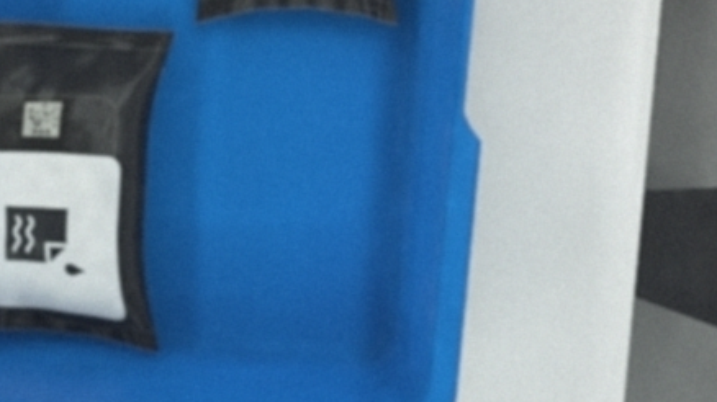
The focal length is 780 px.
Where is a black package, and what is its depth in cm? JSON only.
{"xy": [27, 252], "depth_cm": 31.3}
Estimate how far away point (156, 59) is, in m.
0.318
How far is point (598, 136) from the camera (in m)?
0.343
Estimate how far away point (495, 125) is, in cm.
34.2
